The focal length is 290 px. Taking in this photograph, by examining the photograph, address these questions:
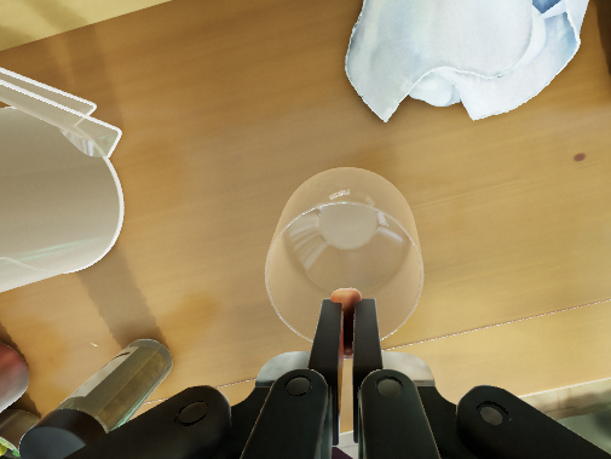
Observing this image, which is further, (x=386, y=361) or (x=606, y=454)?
(x=386, y=361)

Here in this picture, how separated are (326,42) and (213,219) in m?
0.159

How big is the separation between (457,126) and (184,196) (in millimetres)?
219

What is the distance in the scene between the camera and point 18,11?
0.676 ft

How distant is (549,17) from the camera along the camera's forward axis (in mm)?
169

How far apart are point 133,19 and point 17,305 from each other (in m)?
0.258

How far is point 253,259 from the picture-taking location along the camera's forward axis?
0.256m

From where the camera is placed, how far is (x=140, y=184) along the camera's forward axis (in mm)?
255

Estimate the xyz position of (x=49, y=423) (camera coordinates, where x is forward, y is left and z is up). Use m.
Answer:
(0.213, 0.148, -0.114)

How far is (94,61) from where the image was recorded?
23.5 centimetres

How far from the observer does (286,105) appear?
0.219m

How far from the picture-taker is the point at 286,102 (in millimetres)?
218

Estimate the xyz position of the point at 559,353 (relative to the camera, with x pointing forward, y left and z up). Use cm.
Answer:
(23.1, -22.9, -10.9)

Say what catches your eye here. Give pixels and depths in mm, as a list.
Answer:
- light blue cloth (519, 29): 168 mm
- translucent plastic container (33, 182): 204 mm
- jar (140, 361): 268 mm

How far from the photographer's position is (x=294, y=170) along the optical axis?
0.756 feet

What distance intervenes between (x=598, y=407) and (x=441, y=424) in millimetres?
1851

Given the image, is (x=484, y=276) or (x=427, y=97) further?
(x=484, y=276)
